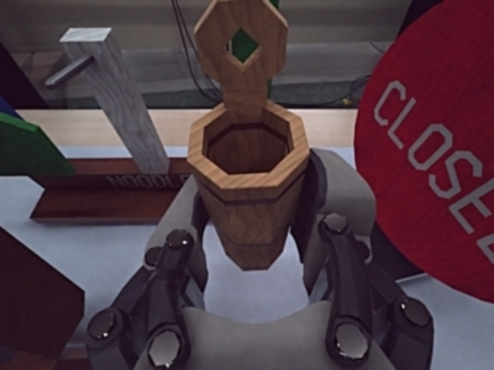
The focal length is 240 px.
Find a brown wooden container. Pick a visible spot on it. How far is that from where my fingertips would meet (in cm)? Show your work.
Where the fingertips would meet: pixel (249, 172), depth ~ 13.1 cm
Brown wooden container: pixel (226, 150), depth ~ 11.0 cm
Forward = object depth - fingertip depth = 11.0 - 13.1 = -2.1 cm
Right of the fingertips ~ -1.1 cm
Down from the fingertips ~ -0.9 cm
Straight-line distance = sqrt(forward**2 + right**2 + down**2) = sqrt((-2.1)**2 + (-1.1)**2 + (-0.9)**2) = 2.5 cm
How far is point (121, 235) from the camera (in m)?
0.259
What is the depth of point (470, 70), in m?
0.124
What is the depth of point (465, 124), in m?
0.131
